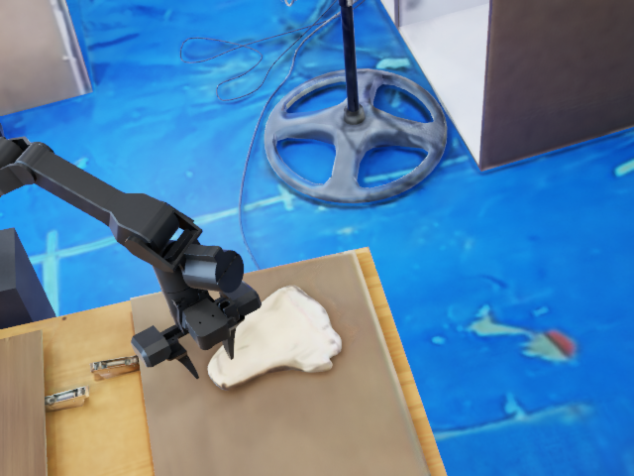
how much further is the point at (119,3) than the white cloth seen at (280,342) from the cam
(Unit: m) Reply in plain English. The point at (119,3) sits 1.64 meters further back.
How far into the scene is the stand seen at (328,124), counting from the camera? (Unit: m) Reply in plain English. Maybe 2.64 meters.
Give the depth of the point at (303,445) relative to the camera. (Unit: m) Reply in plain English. It's roughly 1.42 meters from the lens.
